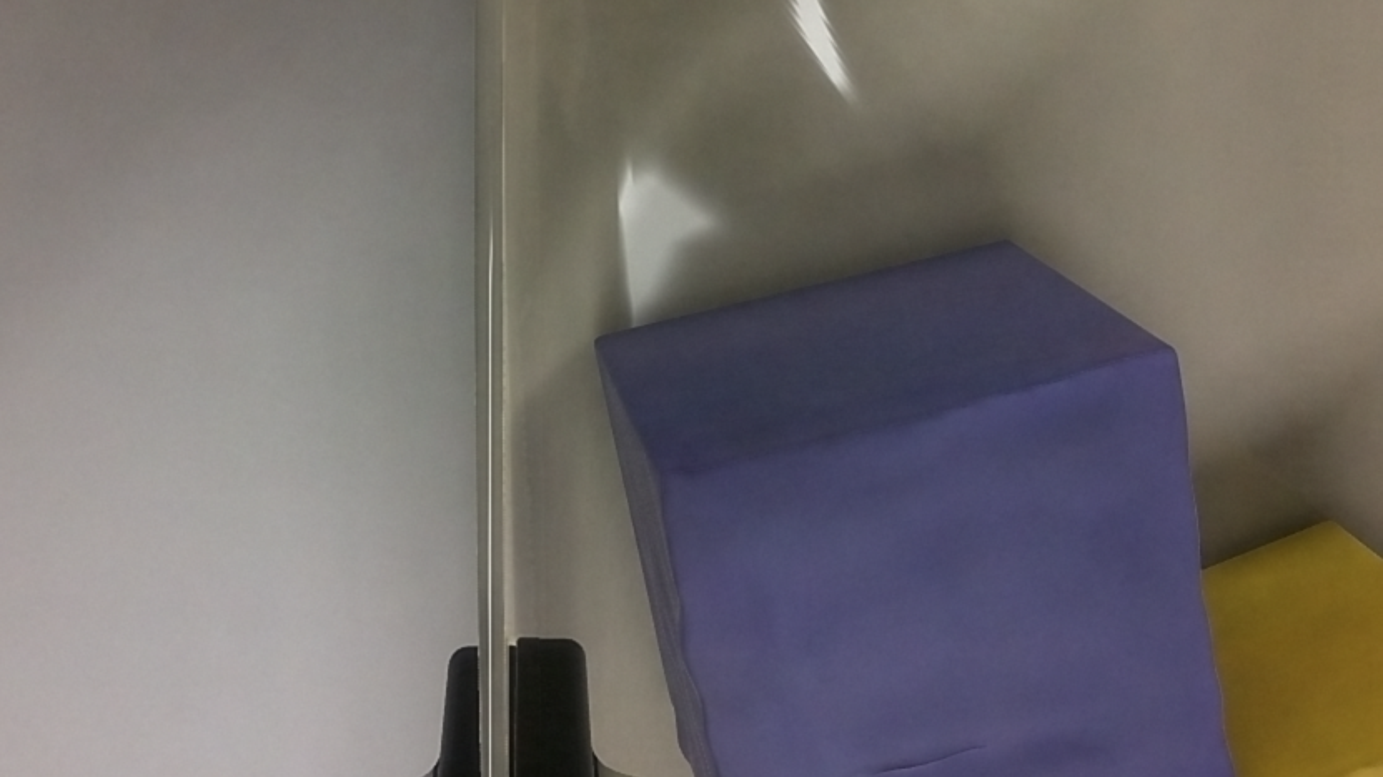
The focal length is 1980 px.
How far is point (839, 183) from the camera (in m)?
0.275
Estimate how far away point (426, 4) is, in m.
0.294
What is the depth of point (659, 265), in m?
0.277
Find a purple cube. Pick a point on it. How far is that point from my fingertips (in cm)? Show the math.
Where the fingertips would meet: at (517, 729), depth ≈ 20.0 cm
Purple cube: at (834, 633), depth ≈ 23.0 cm
Forward = object depth - fingertip depth = 23.0 - 20.0 = 3.0 cm
Right of the fingertips ≈ 3.7 cm
Down from the fingertips ≈ -0.6 cm
Total distance = √(forward² + right² + down²) = √(3.0² + 3.7² + (-0.6)²) = 4.8 cm
